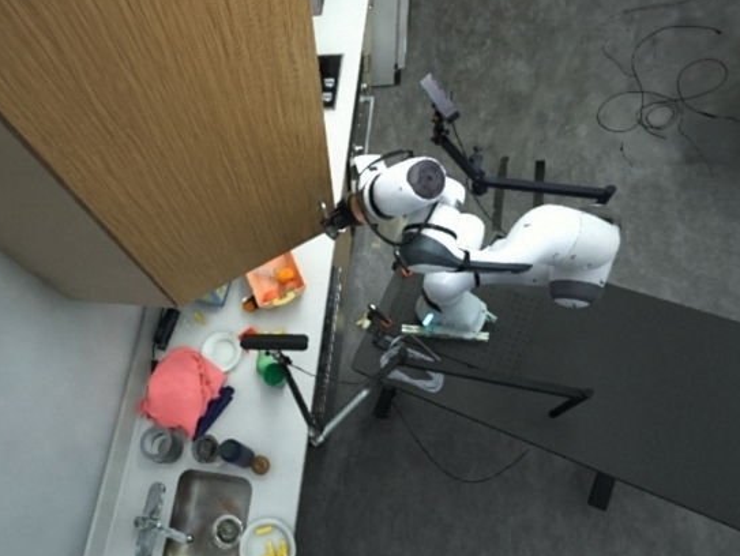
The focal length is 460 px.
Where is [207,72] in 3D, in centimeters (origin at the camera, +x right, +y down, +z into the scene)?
(-25.3, -29.8, 72.8)

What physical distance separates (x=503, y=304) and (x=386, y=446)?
0.994m

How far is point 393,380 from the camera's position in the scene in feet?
5.268

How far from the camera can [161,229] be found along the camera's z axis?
901 mm

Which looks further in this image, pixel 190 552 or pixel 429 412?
pixel 429 412

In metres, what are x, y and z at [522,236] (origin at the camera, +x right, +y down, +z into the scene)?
(0.268, -0.059, 0.989)

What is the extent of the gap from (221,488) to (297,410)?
0.422 metres

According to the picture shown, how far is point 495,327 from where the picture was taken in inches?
64.66

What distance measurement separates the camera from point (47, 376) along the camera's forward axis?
1.050m

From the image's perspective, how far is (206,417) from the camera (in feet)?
4.819

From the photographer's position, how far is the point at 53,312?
108.9cm

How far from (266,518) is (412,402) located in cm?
118.3

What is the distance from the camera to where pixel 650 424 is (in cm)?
154.7

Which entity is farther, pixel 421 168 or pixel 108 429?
pixel 108 429

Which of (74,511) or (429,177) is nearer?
(429,177)

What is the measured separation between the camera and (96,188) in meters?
0.747

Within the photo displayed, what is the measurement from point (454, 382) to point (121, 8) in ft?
4.445
